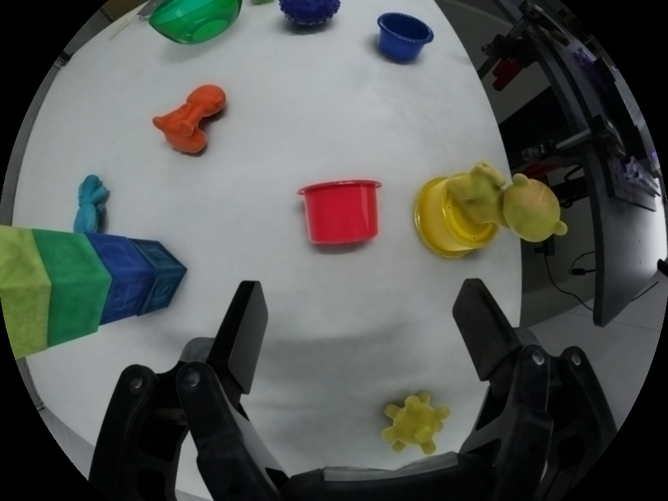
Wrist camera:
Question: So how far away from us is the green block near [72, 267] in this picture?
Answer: 7.6 cm

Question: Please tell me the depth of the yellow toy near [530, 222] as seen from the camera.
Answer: 11.1 cm

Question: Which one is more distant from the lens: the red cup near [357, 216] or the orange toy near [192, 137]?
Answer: The orange toy

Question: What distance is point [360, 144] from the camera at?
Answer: 22.3 cm

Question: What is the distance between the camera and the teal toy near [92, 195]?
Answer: 18.2 cm

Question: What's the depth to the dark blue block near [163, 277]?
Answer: 17.4 cm

